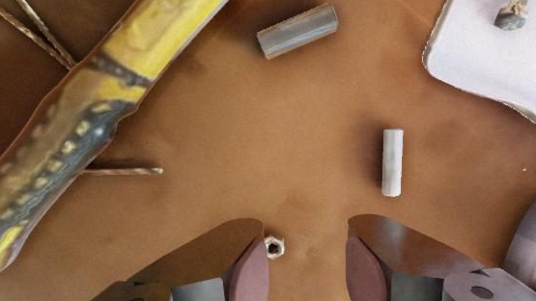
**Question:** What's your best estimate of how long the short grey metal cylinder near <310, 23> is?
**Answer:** 1.6 inches

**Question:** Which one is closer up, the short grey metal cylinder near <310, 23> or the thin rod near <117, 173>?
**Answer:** the short grey metal cylinder

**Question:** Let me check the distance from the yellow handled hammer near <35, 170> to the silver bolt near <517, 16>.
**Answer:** 10.1 inches

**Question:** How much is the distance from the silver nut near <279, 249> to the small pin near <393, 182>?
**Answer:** 3.1 inches

